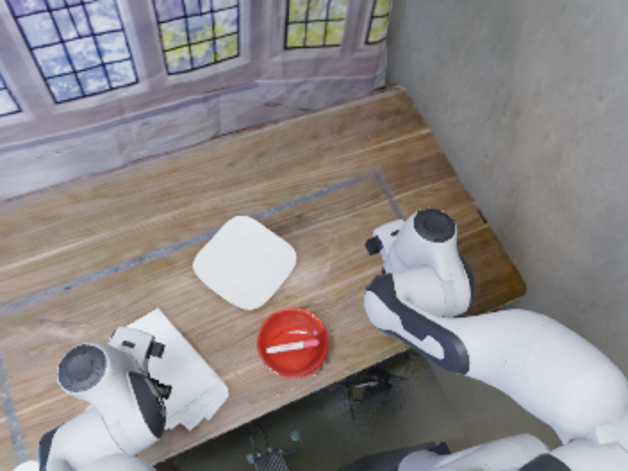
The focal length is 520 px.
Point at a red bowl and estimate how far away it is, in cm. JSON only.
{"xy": [275, 334], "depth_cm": 124.9}
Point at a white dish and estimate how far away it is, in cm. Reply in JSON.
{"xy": [250, 279], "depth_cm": 129.8}
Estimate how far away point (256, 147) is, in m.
1.446
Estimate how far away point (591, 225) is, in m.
1.131
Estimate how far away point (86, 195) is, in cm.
132.2
